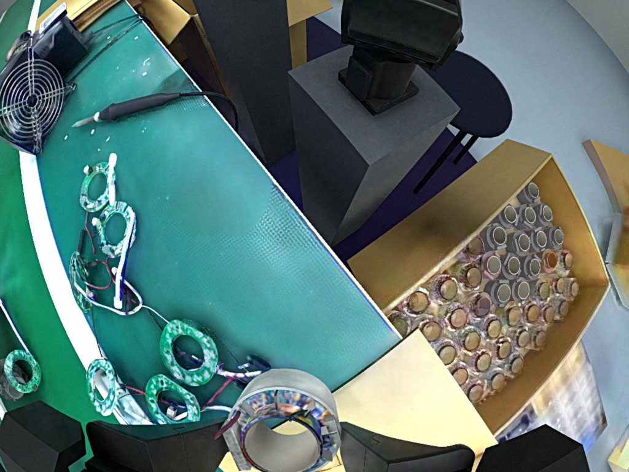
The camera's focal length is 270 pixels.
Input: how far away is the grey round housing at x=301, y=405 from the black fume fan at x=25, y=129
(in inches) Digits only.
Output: 18.6
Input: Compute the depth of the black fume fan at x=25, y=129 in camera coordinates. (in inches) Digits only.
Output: 8.2
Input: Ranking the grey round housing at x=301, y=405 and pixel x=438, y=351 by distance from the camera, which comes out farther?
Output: pixel x=438, y=351
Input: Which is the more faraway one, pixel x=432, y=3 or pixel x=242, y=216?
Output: pixel x=242, y=216
